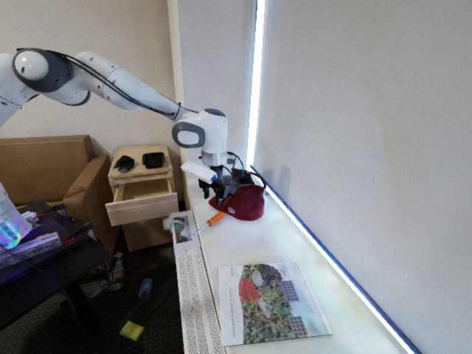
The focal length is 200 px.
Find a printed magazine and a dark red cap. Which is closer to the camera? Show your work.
Printed magazine: at (253, 293), depth ≈ 59.2 cm
Dark red cap: at (243, 198), depth ≈ 88.8 cm
Comparison: 59.2 < 88.8
Closer to the camera: printed magazine
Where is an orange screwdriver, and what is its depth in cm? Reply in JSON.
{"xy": [212, 220], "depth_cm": 83.6}
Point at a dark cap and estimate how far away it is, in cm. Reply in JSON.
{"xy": [248, 180], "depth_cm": 102.6}
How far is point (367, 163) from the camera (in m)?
0.522
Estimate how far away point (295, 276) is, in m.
0.648
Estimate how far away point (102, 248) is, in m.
0.764
